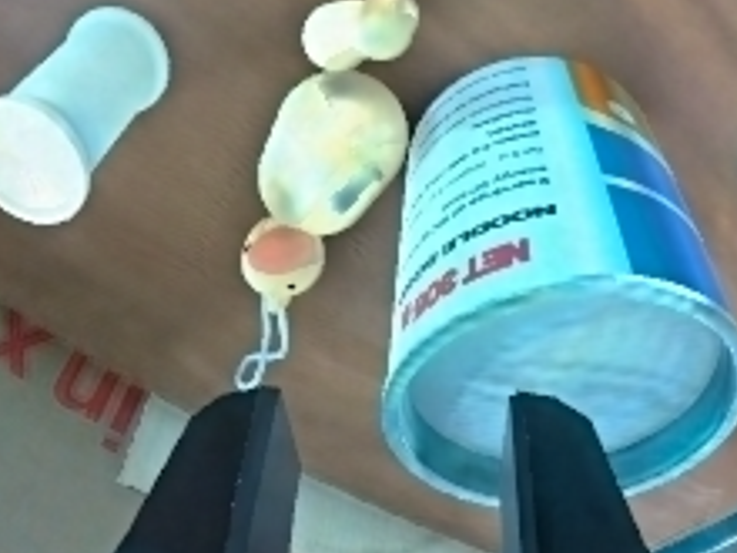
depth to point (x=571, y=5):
13.8cm
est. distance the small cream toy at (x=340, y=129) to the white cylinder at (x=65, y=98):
5.7cm
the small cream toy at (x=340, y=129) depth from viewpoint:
13.7cm
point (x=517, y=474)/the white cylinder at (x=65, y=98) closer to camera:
Point (x=517, y=474)
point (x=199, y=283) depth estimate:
20.9cm
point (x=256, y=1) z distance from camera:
14.6cm
